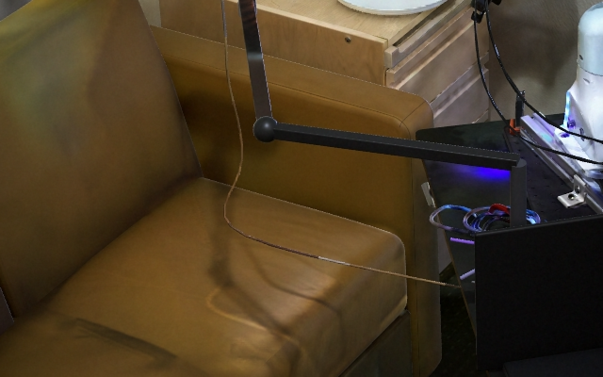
**Question:** Give me the range from the camera to the spot at pixel (228, 326). Reply in plain English.
**Answer:** I'd say 391cm.

**Question:** Estimate the camera's range to the spot at pixel (483, 214). Reply in plain English.
**Answer:** 365cm or so.

**Question:** Tell me how far it is between the spot at pixel (228, 326) and the spot at pixel (489, 179). Reply in plain English.
**Answer:** About 54cm, straight-line.

**Question:** Measure the straight-line distance from the spot at pixel (483, 214) to the spot at pixel (166, 368). Reply in plain English.
**Answer:** 63cm or so.

**Question:** What distance separates the spot at pixel (166, 368) from the camera? Reply in plain English.
**Answer:** Close to 382cm.

